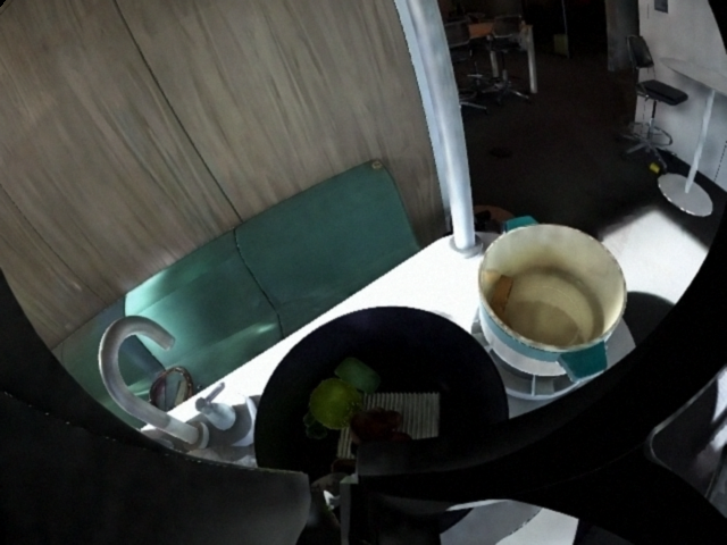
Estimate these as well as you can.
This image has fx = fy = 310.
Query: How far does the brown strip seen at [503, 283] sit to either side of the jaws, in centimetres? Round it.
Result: Looks like 14 cm right.
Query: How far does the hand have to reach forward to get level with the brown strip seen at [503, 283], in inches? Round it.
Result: 8 in.
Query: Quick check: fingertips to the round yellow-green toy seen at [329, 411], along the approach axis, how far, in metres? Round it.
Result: It's 0.14 m.
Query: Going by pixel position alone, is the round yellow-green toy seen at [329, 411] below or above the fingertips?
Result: The round yellow-green toy seen at [329, 411] appears above the fingertips in the photo.
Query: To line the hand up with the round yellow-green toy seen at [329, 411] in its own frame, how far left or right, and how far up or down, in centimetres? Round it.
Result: Move the gripper 1 cm left and 5 cm down.
